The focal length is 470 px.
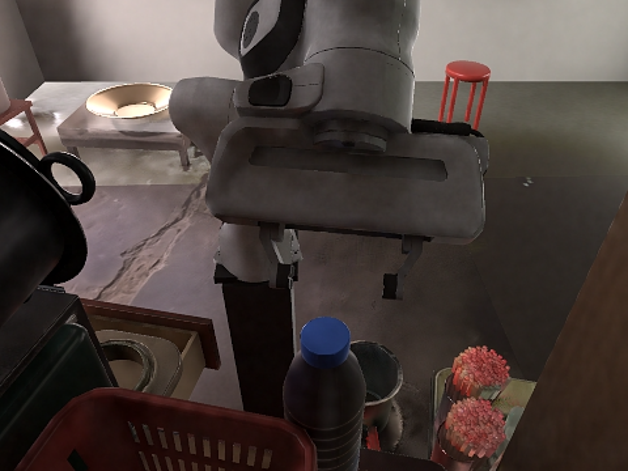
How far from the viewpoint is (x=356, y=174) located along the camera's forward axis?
33.6 cm

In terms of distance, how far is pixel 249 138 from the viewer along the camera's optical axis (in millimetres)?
346

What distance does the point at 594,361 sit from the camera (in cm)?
20.1

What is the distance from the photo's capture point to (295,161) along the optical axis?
1.134 ft

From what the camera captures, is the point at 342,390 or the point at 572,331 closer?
the point at 572,331

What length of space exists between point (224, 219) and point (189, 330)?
66.9 cm

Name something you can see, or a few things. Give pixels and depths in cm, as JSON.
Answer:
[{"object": "red plastic basket", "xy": [97, 427], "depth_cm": 33.0}]

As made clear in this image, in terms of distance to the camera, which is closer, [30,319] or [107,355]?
[30,319]

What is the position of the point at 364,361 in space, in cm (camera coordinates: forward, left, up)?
(161.4, -17.4, -43.4)

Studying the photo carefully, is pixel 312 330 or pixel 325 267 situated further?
pixel 325 267

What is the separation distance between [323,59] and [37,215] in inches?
7.97

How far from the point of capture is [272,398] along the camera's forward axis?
1.24m

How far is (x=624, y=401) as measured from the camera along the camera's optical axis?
0.17m

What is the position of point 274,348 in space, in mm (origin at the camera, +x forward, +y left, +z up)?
(1115, 92, -264)

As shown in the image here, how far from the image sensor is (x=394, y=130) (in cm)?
34.0

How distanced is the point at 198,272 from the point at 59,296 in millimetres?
1878

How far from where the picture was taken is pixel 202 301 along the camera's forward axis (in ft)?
6.78

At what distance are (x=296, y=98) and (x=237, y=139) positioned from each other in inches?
2.04
